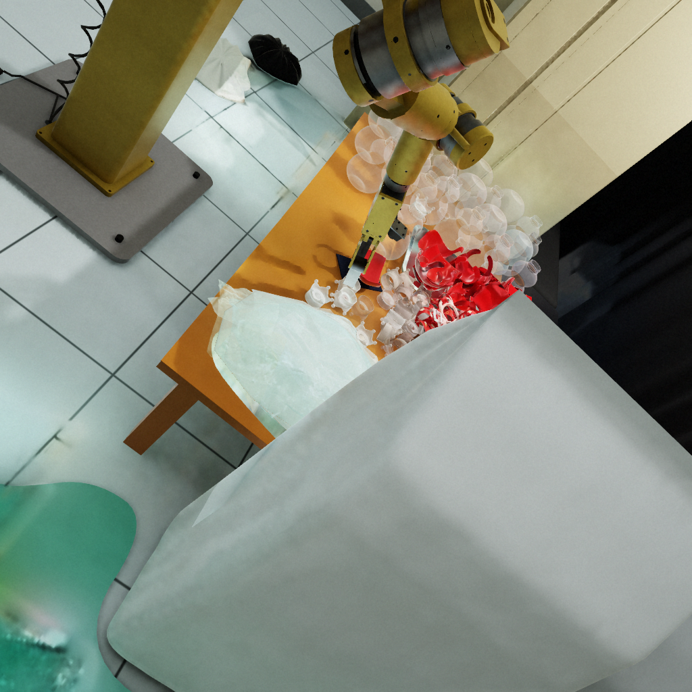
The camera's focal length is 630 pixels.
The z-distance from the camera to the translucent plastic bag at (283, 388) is 93 centimeters.
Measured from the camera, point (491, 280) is 160 centimeters away.
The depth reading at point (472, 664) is 65 centimeters.
